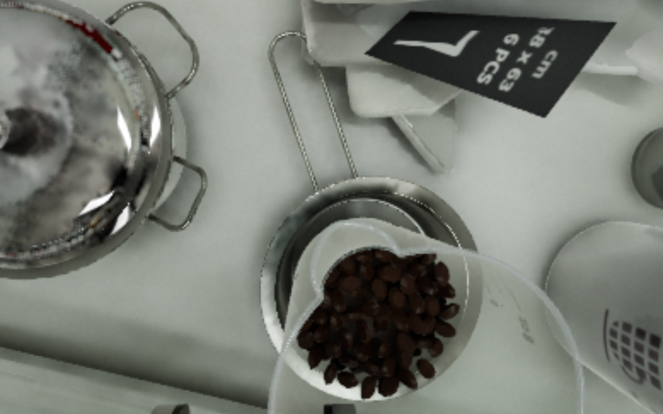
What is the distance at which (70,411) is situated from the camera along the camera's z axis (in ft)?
0.441

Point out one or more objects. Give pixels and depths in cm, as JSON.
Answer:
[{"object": "round metal kitchenware", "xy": [57, 138], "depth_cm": 9.6}]

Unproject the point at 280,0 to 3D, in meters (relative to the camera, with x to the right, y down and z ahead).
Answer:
(-0.027, -0.107, 0.146)

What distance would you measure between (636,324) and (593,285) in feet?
0.071

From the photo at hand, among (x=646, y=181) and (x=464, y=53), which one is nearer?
(x=464, y=53)

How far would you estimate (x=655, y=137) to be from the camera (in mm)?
181

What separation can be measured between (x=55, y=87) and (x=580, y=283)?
233 millimetres

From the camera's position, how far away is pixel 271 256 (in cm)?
14.2

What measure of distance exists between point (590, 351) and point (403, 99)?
0.146 m

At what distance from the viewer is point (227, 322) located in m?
0.170

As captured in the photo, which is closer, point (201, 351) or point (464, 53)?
point (464, 53)

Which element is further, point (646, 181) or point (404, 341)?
point (646, 181)

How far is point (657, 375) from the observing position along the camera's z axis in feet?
0.457

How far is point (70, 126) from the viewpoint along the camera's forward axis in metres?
0.096

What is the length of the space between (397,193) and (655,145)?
0.147m

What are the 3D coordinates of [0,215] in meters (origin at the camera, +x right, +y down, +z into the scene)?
(-0.110, 0.001, 0.098)

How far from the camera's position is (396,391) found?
146 millimetres

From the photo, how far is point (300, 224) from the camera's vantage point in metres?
0.141
